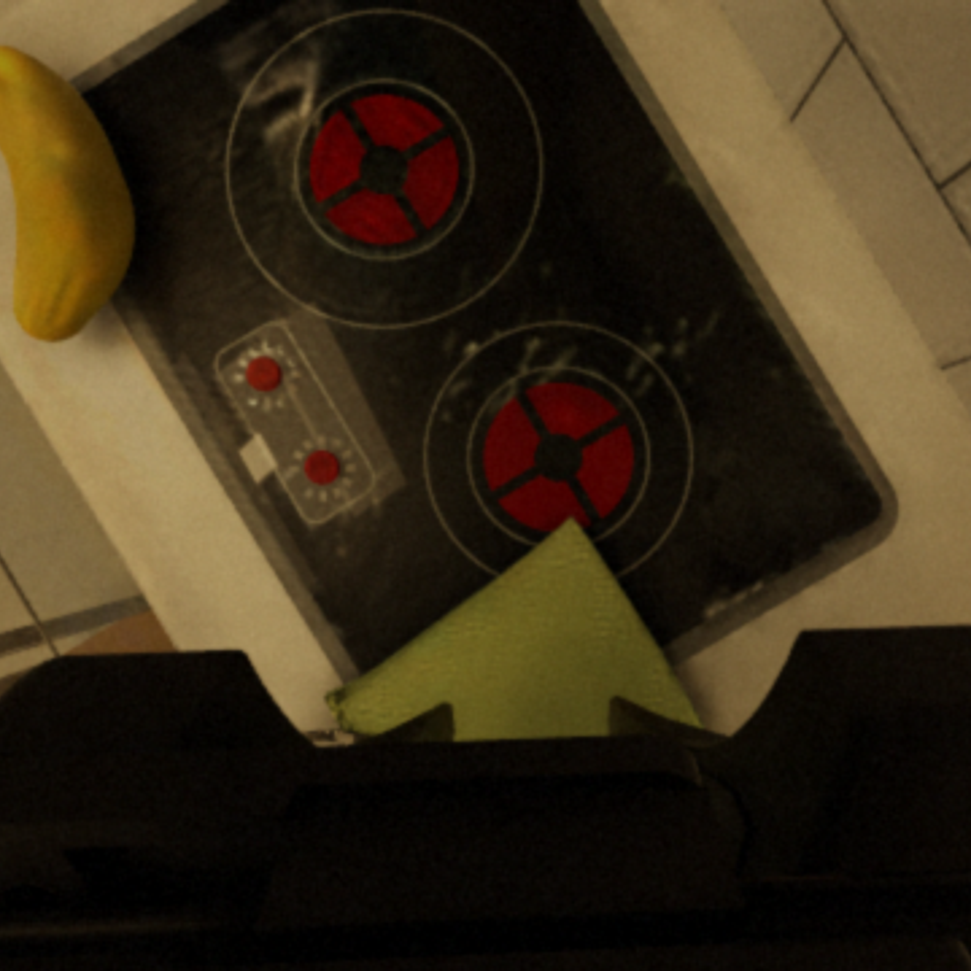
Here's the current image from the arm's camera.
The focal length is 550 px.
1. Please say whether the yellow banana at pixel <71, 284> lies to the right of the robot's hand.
No
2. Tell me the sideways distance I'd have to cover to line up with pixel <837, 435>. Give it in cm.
Right: 10.5 centimetres
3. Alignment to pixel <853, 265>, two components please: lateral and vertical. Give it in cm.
Right: 11.3 centimetres / up: 10.7 centimetres
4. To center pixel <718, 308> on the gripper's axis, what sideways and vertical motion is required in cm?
Right: 6.6 centimetres / up: 9.5 centimetres
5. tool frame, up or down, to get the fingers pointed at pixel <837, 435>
Up
